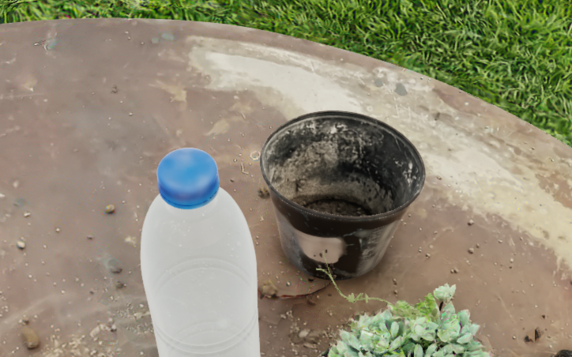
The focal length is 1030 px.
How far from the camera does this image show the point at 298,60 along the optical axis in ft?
3.29

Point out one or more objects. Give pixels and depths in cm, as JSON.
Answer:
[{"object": "black plastic pot", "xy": [334, 185], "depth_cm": 85.8}]

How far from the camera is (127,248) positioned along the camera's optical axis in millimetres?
828

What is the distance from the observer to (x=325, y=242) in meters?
0.77

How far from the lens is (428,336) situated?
614mm

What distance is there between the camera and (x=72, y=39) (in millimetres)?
1022

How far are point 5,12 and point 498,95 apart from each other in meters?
1.00

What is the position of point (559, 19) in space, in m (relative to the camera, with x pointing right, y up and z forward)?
(0.556, 0.323, 2.087)

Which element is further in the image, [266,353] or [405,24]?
[405,24]

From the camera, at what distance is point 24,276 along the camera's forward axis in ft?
2.65

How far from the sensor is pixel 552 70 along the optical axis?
2002mm

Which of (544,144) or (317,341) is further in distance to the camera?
(544,144)

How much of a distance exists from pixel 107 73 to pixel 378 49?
1.11 meters

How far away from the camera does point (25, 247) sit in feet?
2.72

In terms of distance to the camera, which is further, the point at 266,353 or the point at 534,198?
the point at 534,198

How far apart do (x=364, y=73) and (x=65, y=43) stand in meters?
0.30

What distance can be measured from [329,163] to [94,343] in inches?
9.30

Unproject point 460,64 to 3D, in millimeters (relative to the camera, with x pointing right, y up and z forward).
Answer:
(343, 224, 2016)
